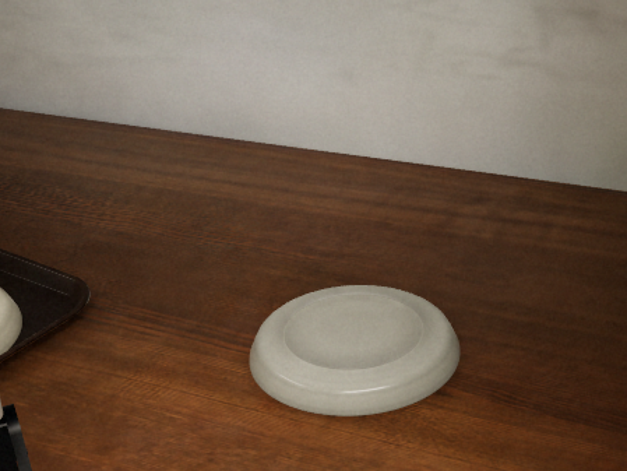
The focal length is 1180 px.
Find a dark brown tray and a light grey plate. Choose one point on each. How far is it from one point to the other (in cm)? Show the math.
Dark brown tray: pixel (53, 288), depth ≈ 114.4 cm
Light grey plate: pixel (302, 357), depth ≈ 98.9 cm
Difference across the image ≈ 25.7 cm
Depth difference = 114.4 − 98.9 = 15.5 cm
Straight-line distance = √(difference across the image² + depth difference²) = √(25.7² + 15.5²) = 30.0 cm
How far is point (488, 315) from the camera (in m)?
1.071
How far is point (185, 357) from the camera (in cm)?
104.0
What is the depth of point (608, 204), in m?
1.240
